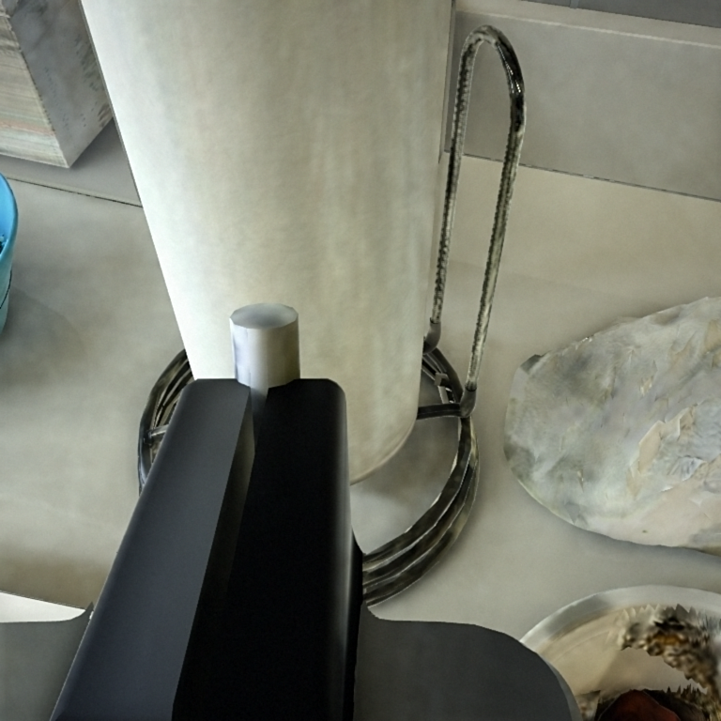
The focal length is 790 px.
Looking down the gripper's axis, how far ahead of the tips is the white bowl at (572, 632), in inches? Roughly 5.9 in.
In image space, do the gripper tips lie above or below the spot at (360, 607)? Above.
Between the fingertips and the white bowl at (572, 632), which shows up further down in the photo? The white bowl at (572, 632).
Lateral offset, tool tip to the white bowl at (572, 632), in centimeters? 8.5 cm to the right.
